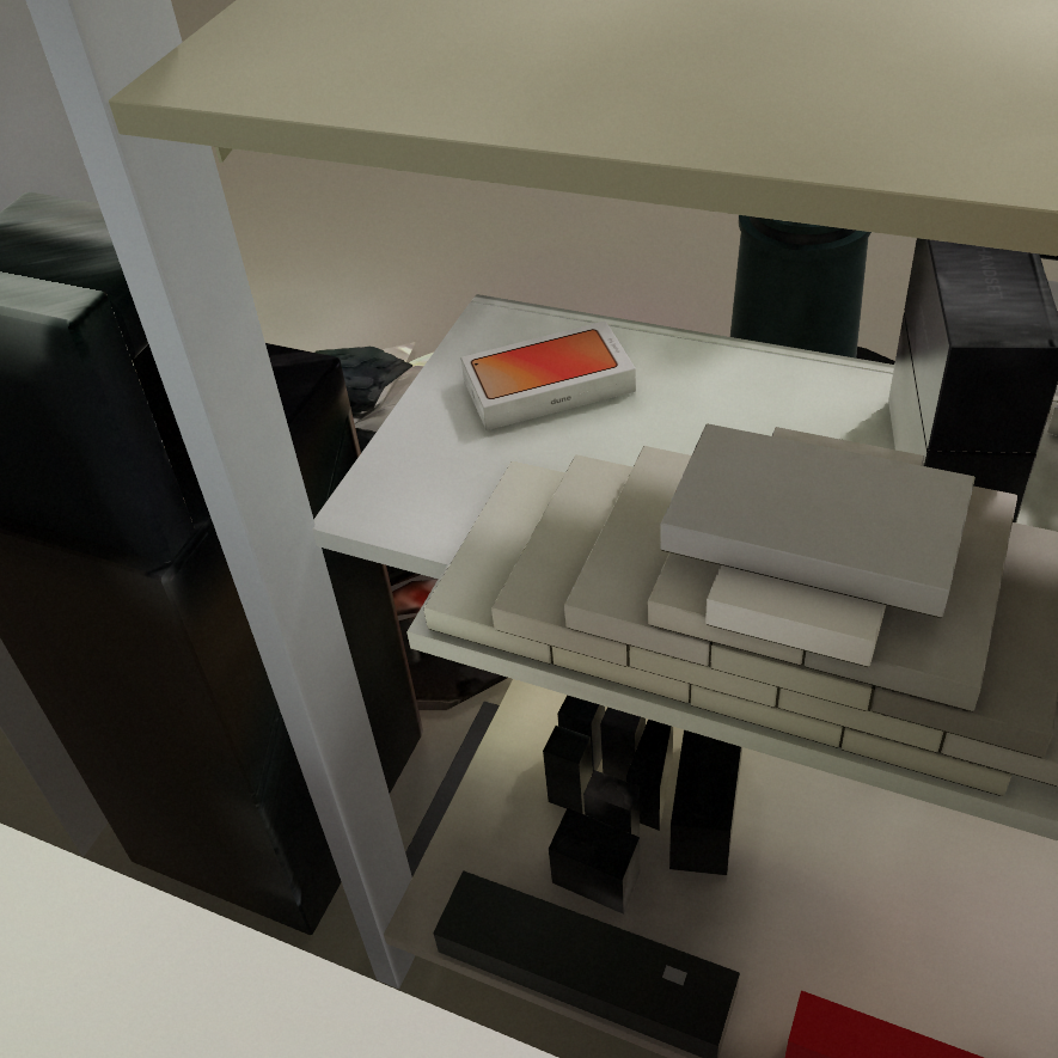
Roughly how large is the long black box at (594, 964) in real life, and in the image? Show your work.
Physical size ≈ 33.1 cm
Opposite edges: (446, 905), (729, 1018)
Size in the image = sqrt((729 - 446)^2 + (1018 - 905)^2) = 305 px
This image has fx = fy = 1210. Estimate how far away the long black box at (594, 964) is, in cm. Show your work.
Depth = focal length * physical size / size in the image = 1210 * 33.1 / 305 = 131.3 cm
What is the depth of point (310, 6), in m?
0.77
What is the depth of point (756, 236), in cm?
144.4
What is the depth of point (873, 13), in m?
0.67
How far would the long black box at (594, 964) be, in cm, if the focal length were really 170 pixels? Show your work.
Depth = focal length * physical size / size in the image = 170 * 33.1 / 305 = 18.4 cm
